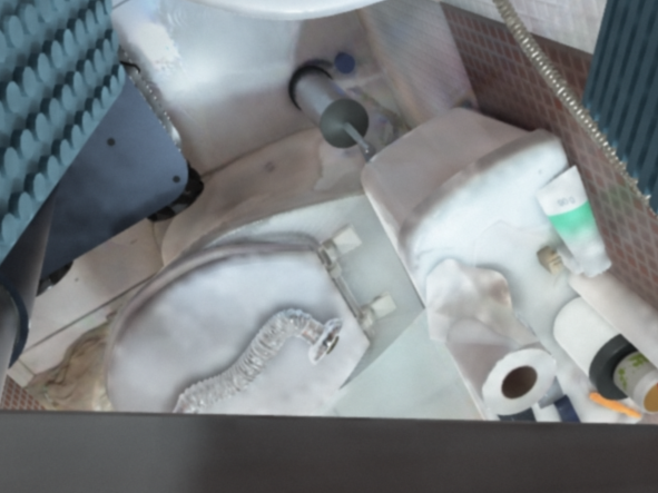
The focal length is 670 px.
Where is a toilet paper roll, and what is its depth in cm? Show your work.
Position in the image: (480, 336)
Edges: (439, 263), (528, 407)
Size in pixels = sqrt((528 - 439)^2 + (407 - 263)^2) = 169 px
Real size: about 19.4 cm
Depth = focal length * real size / size in pixels = 670 * 19.4 / 169 = 76.9 cm
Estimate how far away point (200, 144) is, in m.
1.437
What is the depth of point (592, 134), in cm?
59.3
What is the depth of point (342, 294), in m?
1.192
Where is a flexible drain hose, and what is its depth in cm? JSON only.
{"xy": [310, 326], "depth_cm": 110.6}
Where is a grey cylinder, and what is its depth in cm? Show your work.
Position in the image: (318, 87)
Edges: (318, 130), (351, 96)
Size in pixels = sqrt((351 - 318)^2 + (130 - 96)^2) = 47 px
Real size: about 8.6 cm
Depth = focal length * real size / size in pixels = 670 * 8.6 / 47 = 122.6 cm
